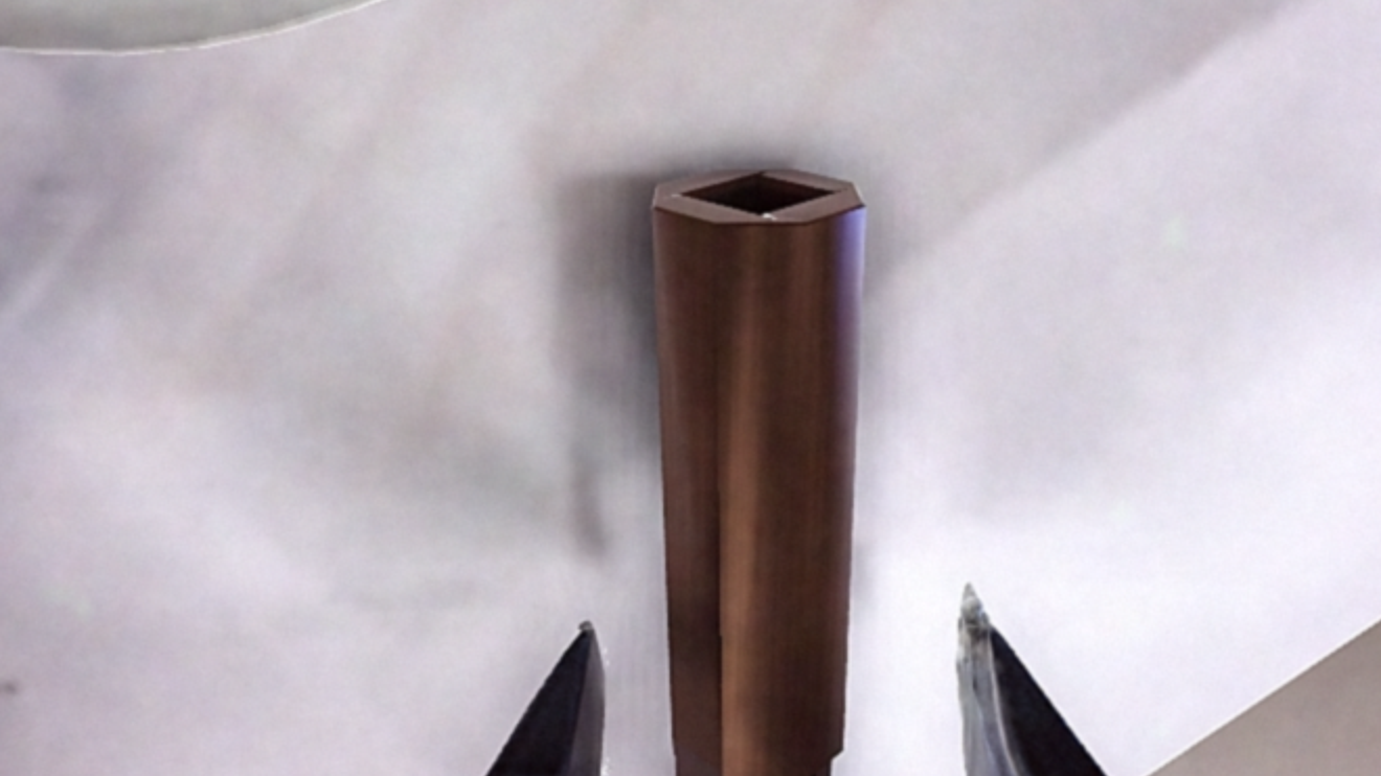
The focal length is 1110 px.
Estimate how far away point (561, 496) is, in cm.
13.3
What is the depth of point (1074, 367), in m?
0.13
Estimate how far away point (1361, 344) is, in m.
0.13
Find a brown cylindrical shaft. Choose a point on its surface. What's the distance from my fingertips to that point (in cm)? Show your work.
Where the fingertips would meet: pixel (778, 655), depth ≈ 12.5 cm
Brown cylindrical shaft: pixel (764, 664), depth ≈ 11.8 cm
Ahead = object depth - fingertip depth = 11.8 - 12.5 = -0.7 cm
Right of the fingertips ≈ -0.2 cm
Down from the fingertips ≈ -0.1 cm
Straight-line distance = √(ahead² + right² + down²) = √((-0.7)² + (-0.2)² + (-0.1)²) = 0.7 cm
